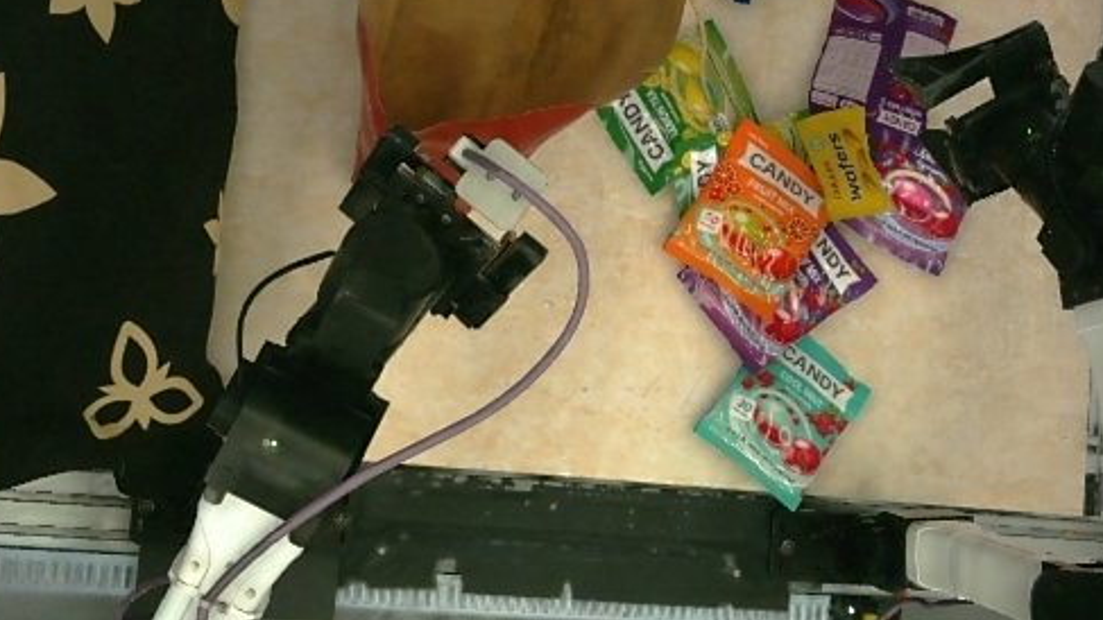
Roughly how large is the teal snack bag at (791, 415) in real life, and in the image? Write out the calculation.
Actual size: about 12.1 cm
Edge pixels: (736, 371), (831, 447)
Size in pixels = sqrt((831 - 736)^2 + (447 - 371)^2) = 122 px
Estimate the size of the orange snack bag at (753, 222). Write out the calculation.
Actual size: about 14.9 cm
Edge pixels: (717, 280), (795, 156)
Size in pixels = sqrt((795 - 717)^2 + (280 - 156)^2) = 146 px
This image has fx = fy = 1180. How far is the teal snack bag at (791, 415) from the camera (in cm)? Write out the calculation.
Distance = focal length * actual size / size in pixels = 1180 * 12.1 / 122 = 117.0 cm
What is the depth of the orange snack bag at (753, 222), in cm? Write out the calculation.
Distance = focal length * actual size / size in pixels = 1180 * 14.9 / 146 = 120.4 cm
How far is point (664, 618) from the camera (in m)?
1.158
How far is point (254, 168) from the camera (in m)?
1.120
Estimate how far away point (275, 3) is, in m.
1.135
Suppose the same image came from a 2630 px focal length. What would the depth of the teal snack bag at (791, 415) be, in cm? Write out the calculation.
Distance = focal length * actual size / size in pixels = 2630 * 12.1 / 122 = 260.8 cm
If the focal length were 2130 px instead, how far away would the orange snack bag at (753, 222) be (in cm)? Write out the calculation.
Distance = focal length * actual size / size in pixels = 2130 * 14.9 / 146 = 217.4 cm
